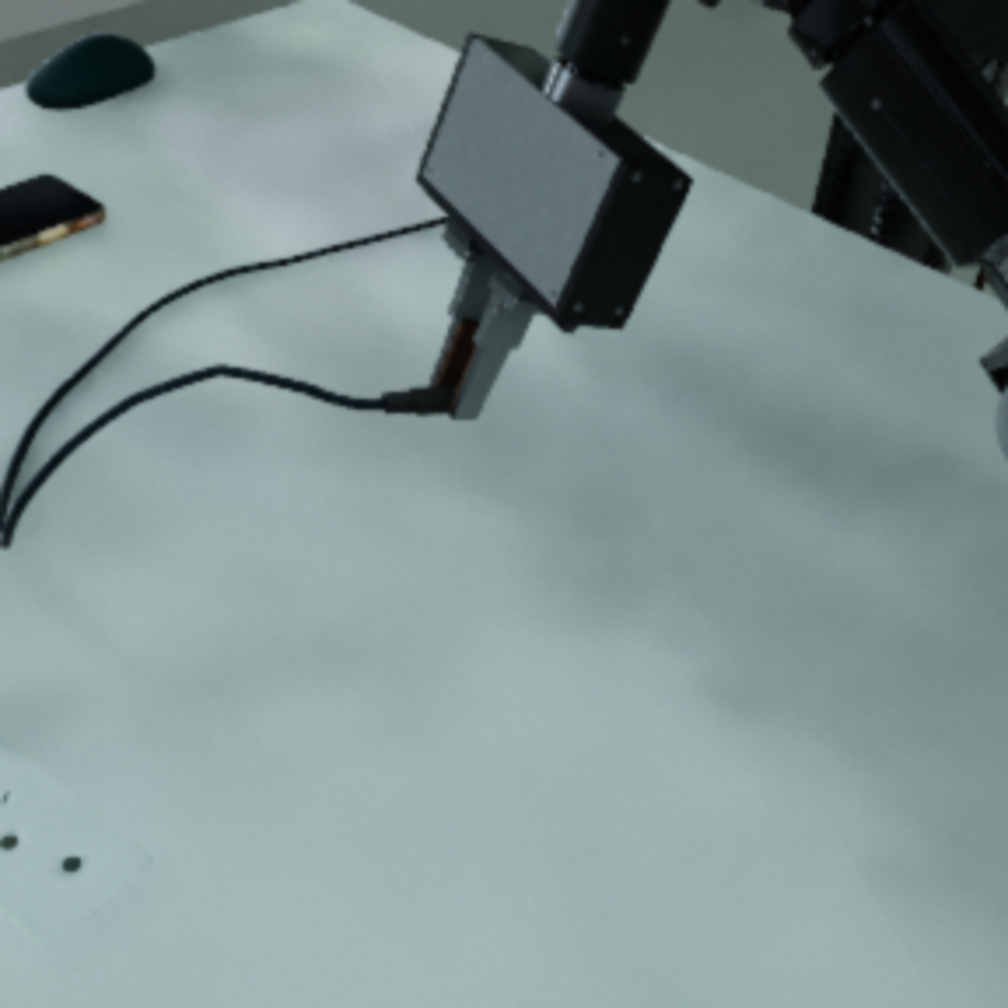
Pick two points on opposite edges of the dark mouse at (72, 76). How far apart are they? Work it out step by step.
True size ≈ 11.0 cm
Opposite edges: (26, 94), (146, 49)
Size in the image = √((146 − 26)² + (94 − 49)²) = 128 px
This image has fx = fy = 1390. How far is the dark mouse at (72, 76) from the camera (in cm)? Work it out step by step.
Distance = focal length × true size / size in the image = 1390 × 11.0 / 128 = 119.5 cm
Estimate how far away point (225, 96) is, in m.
1.234
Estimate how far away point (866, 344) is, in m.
1.069
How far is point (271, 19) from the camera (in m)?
1.365
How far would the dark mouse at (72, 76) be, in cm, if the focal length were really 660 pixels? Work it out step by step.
Distance = focal length × true size / size in the image = 660 × 11.0 / 128 = 56.7 cm
